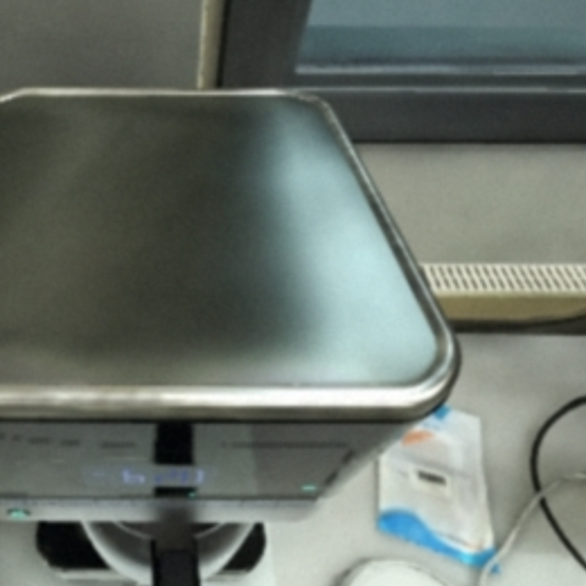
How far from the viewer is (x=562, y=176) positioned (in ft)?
2.157

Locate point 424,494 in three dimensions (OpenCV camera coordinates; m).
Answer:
(0.134, 0.254, 0.652)

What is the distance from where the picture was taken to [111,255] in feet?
0.488

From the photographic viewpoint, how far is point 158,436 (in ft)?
0.428

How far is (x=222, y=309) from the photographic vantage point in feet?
0.483

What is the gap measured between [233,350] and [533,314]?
2.371ft

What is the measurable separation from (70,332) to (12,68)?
0.274 meters

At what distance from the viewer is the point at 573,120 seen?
57.9cm

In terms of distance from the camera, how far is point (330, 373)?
0.471 feet

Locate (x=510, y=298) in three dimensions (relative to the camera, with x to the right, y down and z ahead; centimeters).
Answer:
(25.9, 0.2, 73.9)

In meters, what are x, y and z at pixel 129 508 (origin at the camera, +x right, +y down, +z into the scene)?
(-0.081, 0.100, 0.191)

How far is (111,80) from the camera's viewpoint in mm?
300

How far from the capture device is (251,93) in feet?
0.819

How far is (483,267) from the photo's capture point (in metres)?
0.755
